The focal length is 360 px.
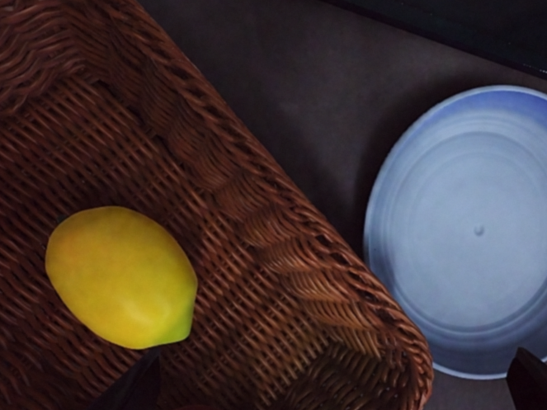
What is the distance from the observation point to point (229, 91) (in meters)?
0.227

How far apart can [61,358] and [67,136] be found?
0.121m

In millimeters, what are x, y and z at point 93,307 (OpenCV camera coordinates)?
(-75, 43, 161)

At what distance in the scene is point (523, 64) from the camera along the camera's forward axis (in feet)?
0.795

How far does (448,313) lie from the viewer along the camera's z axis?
0.835 ft

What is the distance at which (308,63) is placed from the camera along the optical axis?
23.2cm

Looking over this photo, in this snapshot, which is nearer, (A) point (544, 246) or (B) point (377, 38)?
(B) point (377, 38)

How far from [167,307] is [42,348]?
0.321 ft

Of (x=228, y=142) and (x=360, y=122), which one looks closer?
(x=228, y=142)

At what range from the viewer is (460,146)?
24.6cm

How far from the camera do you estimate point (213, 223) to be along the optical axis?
0.216 meters

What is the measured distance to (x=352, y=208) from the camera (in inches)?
9.58

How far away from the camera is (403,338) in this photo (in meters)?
0.183

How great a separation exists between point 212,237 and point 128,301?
66 millimetres

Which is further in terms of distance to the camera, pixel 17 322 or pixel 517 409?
pixel 17 322

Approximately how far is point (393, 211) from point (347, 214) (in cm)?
3.3

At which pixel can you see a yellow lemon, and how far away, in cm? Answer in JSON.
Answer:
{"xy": [107, 290], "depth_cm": 16.0}

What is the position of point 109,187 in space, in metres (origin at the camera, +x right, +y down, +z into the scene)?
(-0.090, -0.010, 0.210)
